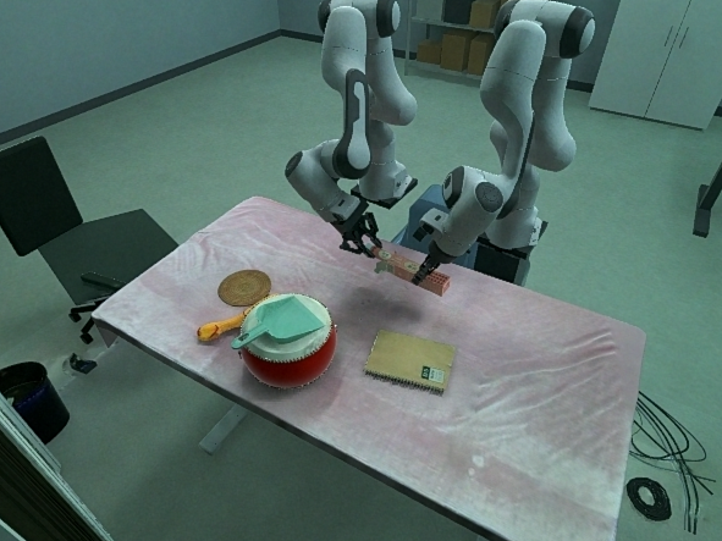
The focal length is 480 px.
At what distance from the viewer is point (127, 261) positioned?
195.6 cm

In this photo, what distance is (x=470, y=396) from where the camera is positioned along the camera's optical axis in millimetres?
1119

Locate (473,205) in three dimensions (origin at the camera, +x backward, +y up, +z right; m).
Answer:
(-1.010, 0.137, 0.238)

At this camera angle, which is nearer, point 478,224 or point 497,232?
point 478,224

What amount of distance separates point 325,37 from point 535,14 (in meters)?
0.485

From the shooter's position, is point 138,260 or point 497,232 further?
point 138,260

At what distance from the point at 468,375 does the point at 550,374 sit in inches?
7.80

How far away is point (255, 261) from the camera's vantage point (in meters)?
1.487

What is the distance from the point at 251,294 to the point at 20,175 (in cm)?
122.0

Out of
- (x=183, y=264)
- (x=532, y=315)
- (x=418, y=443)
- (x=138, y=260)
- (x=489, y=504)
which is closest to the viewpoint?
(x=489, y=504)

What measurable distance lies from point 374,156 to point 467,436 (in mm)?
961

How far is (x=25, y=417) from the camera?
1689mm

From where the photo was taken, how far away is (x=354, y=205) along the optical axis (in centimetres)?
117.7

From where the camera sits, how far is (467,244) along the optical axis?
1.094m

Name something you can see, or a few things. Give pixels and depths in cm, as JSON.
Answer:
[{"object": "brown spiral notebook", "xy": [407, 364], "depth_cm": 117.1}, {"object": "green dustpan", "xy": [296, 319], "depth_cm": 112.8}, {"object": "yellow rubber chicken", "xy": [210, 329], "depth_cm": 124.0}, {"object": "brown woven round coaster", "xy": [230, 291], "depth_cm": 138.0}, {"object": "office chair", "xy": [49, 227], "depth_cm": 203.9}, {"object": "red drum", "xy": [299, 363], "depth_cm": 106.5}]

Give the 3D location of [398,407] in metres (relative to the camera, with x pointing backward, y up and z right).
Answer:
(-1.098, -0.313, 0.086)

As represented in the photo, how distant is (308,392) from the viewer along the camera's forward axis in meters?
1.128

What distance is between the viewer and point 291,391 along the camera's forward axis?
3.709 feet
